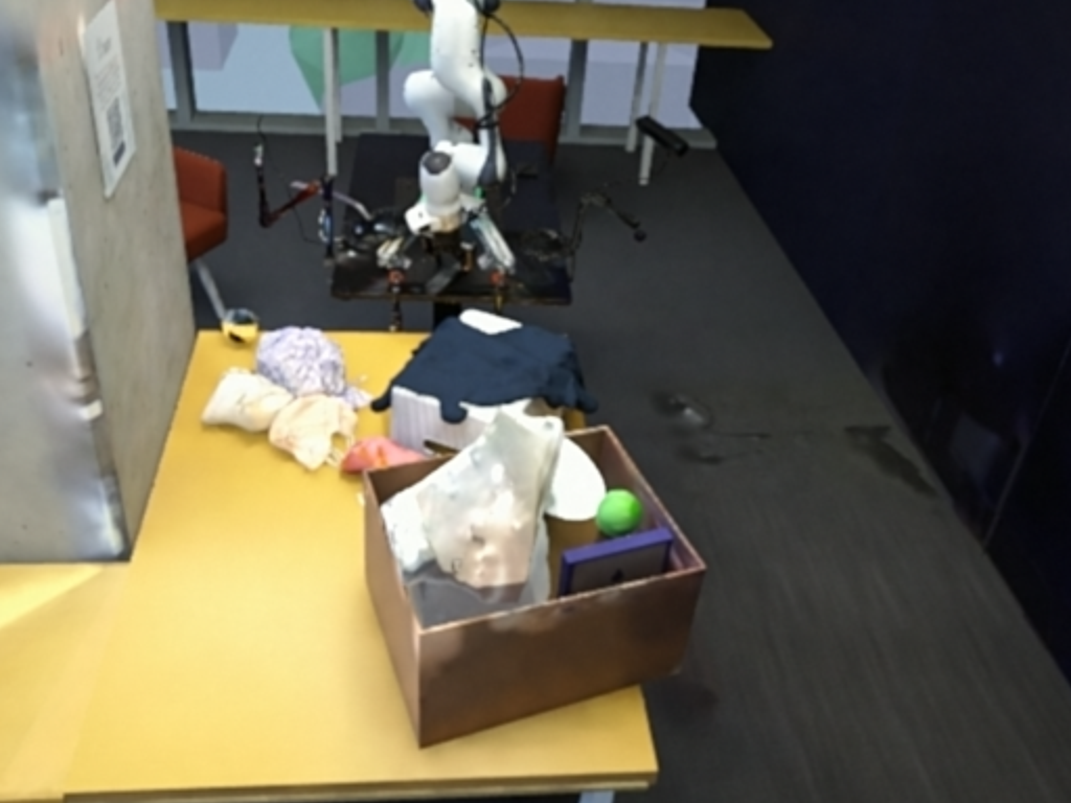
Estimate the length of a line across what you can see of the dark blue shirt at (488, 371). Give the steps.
Physical size ≈ 41.3 cm
Edge pixels: (399, 371), (581, 371)
Apparent size = 581 - 399 = 182 px
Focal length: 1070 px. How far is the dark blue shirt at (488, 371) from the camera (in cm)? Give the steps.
Distance from the camera = focal length * physical size / apparent size = 1070 * 41.3 / 182 = 242.8 cm
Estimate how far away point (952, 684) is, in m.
2.83
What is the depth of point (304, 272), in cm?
432.0
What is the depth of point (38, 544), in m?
1.96
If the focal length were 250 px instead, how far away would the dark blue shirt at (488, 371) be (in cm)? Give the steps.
Distance from the camera = focal length * physical size / apparent size = 250 * 41.3 / 182 = 56.7 cm
